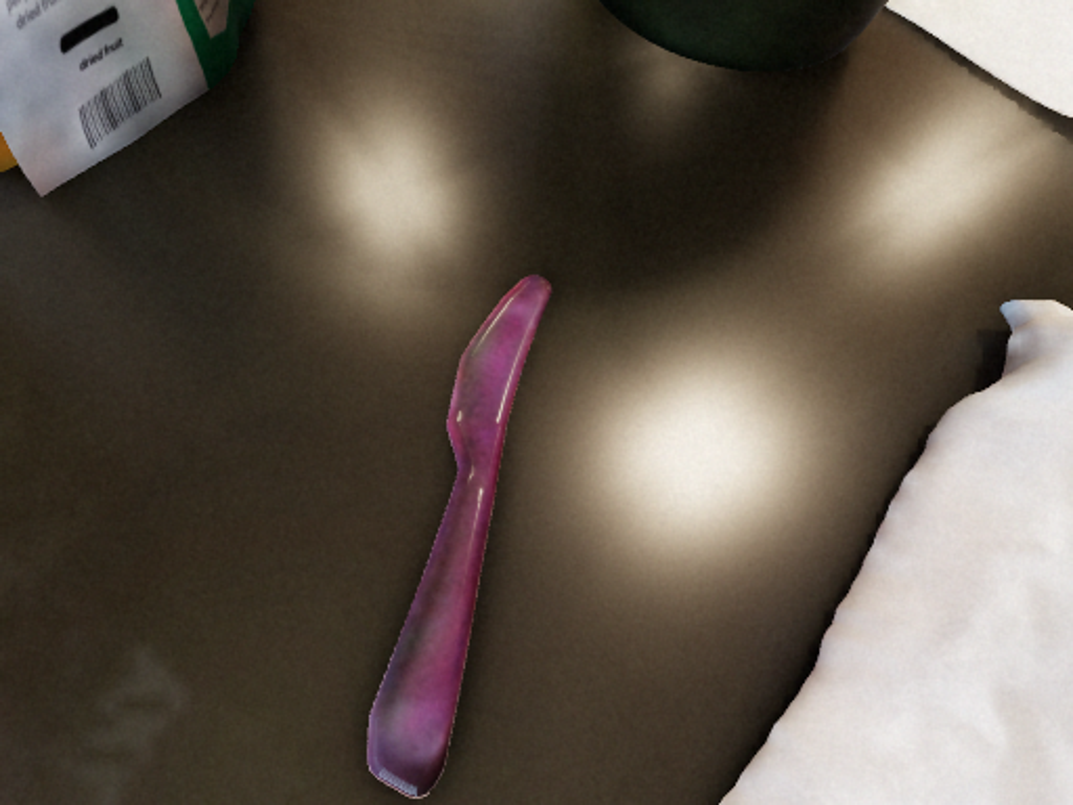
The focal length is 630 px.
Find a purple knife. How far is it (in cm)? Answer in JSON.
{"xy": [407, 745], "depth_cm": 17.2}
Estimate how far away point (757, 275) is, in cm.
26.6
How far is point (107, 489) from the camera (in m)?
0.199
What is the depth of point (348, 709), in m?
0.180
